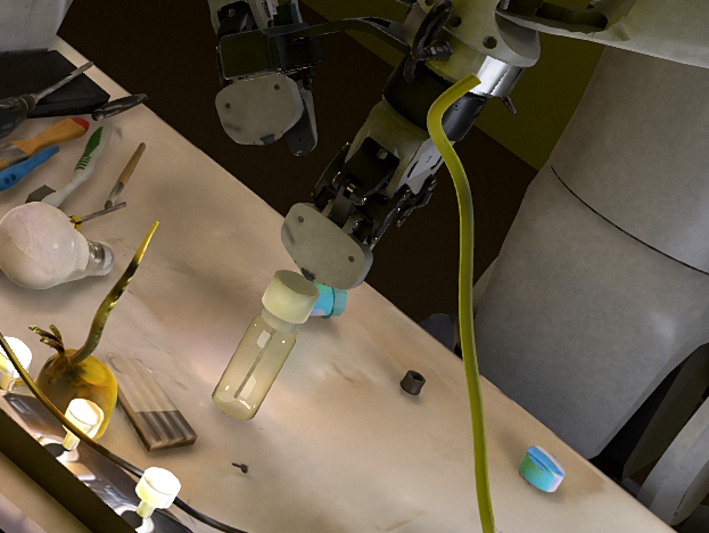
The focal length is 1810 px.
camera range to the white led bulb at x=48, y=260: 116 centimeters.
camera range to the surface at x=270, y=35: 107 centimeters.
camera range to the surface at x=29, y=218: 116 centimeters.
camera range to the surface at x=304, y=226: 109 centimeters.
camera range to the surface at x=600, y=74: 147 centimeters.
